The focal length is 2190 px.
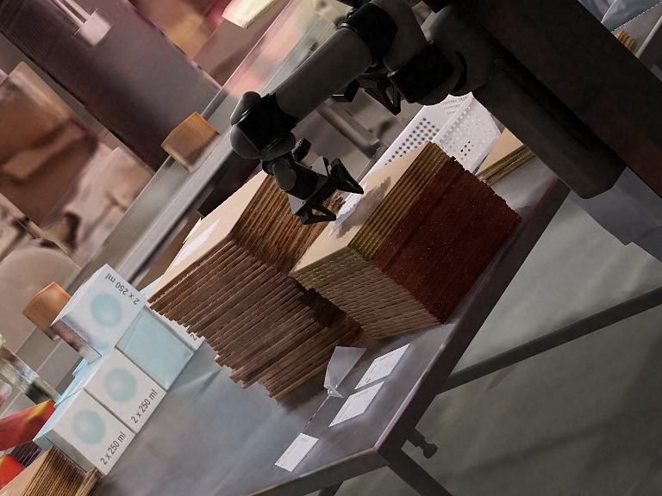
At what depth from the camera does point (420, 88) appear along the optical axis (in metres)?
3.55

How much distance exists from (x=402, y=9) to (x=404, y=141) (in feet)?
3.82

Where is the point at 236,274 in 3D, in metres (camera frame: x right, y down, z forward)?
(-0.179, 0.050, 4.142)

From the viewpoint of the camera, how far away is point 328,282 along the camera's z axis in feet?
13.15

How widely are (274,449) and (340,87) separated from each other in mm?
884

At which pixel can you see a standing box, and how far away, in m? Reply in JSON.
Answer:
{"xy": [124, 381], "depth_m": 5.267}

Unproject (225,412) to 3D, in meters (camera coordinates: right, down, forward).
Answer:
(-0.226, 0.353, 4.671)

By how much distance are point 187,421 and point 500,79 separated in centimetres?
157.1

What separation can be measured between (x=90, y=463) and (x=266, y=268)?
1254 millimetres

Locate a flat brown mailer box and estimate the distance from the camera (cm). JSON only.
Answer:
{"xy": [427, 181], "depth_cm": 387.5}

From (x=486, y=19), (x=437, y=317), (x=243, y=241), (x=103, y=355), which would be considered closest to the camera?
(x=486, y=19)

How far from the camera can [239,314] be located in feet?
13.87

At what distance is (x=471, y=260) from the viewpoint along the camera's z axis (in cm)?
387.4

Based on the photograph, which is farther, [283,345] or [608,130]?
[283,345]

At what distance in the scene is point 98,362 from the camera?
5290 mm

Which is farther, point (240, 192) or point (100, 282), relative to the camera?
point (100, 282)

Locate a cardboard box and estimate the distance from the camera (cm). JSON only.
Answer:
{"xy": [240, 237], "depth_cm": 410.3}

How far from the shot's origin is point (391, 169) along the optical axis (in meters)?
3.99

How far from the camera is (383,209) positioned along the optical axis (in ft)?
12.58

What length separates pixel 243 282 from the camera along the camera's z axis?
4.14 metres
